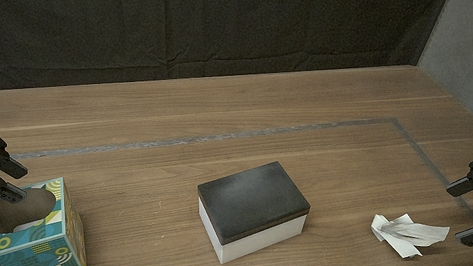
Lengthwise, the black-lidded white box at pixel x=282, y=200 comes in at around 16.5 centimeters.
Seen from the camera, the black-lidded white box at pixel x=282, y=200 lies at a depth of 57.9 centimeters.
